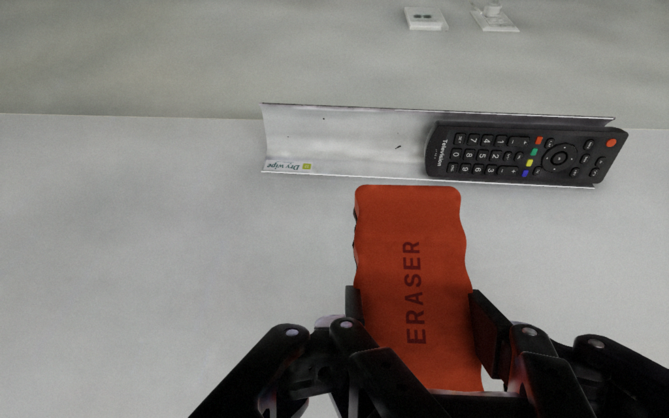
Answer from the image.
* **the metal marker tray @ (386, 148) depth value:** 33.4 centimeters.
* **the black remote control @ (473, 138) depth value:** 29.0 centimeters.
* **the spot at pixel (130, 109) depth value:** 45.1 centimeters.
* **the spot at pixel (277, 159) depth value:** 33.6 centimeters.
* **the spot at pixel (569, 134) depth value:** 28.4 centimeters.
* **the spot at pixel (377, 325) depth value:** 15.0 centimeters.
